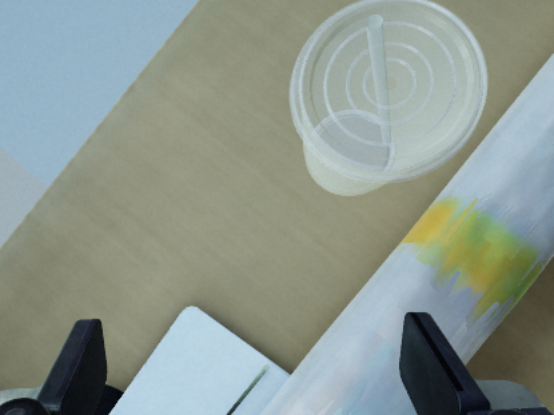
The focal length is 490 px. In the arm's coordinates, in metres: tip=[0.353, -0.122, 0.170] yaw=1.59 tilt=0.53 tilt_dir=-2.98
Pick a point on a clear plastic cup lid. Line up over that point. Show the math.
Clear plastic cup lid: pixel (433, 58)
Where the gripper would land: (261, 301)
Offset right in the image ≈ 0.087 m
Offset up in the image ≈ 0.123 m
Image right, in the arm's axes = (cos(yaw), sin(yaw)) = (cos(1.59), sin(1.59)) = (-0.019, 1.000)
Image up, in the arm's axes = (-sin(yaw), cos(yaw)) = (-1.000, -0.019)
Move = offset right × image right + offset up × image up = 0.087 × (-0.019, 1.000) + 0.123 × (-1.000, -0.019) = (-0.125, 0.085) m
New position = tip + move = (0.353, -0.122) + (-0.125, 0.085) = (0.228, -0.037) m
Length of the move = √((-0.125)² + 0.085²) = 0.151 m
Already lined up (within 0.02 m)? 0.151 ≥ 0.02, so no
